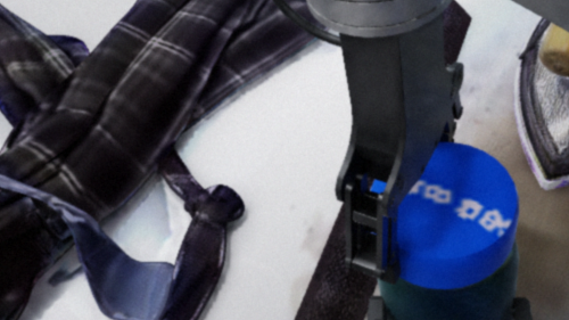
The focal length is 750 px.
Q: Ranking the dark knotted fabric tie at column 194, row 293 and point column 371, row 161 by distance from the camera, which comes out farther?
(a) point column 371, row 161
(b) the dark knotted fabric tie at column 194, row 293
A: b
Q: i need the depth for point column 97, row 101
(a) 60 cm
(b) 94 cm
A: a
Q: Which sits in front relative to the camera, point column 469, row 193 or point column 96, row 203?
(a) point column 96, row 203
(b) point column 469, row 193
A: b
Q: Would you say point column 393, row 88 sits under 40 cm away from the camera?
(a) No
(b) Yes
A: b
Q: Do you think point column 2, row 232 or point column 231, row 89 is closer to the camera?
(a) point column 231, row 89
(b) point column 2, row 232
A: b
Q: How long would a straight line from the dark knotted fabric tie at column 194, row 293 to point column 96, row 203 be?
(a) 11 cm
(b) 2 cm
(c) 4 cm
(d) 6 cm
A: a
